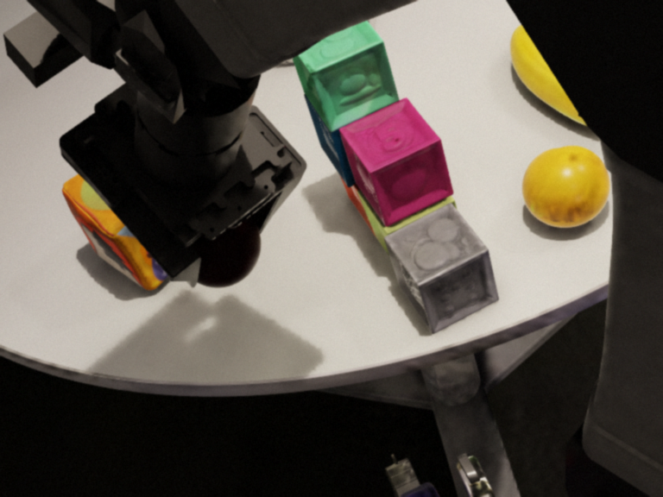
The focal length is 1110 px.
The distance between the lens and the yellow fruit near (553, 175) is 774mm.
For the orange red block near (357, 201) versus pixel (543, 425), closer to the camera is the orange red block near (357, 201).
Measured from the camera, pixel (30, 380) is 1846mm away.
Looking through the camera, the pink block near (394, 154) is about 750mm away.
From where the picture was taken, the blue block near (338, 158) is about 792mm away.
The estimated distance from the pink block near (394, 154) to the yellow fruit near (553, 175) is 116mm.
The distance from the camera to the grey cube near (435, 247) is 752mm.
